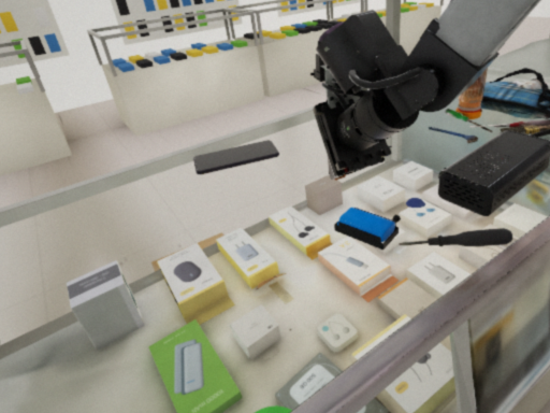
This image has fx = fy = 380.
Query: I need to know if the blue battery pack located at (355,221) is closer than 20 cm to the camera. Yes or no?
Result: No
Query: I want to know how far the black phone located at (269,151) is from the black plastic case located at (505,171). Give it in cm. Just the number.
Result: 42.2
Query: Depth of the black plastic case located at (505,171) from the viewer (cm)? Just the number.
Result: 50.6
Query: For the black phone located at (269,151) and point (481,309), whose distance to the camera is larger?
Result: black phone located at (269,151)
Query: Tell me which of point (493,12) and the black screwdriver located at (473,241) sits nearer to the lens.
Result: point (493,12)
Query: From this vantage point, how far off is point (461,333) (cm)? Just the number.
Result: 41.9
Query: If you stretched a string from the blue battery pack located at (355,221) straight to point (493,12), how long would it be (cm)? Just the number.
Result: 29.2
Query: If I'm looking through this camera, how far away is point (509,351) (cm)? Just the number.
Result: 47.7
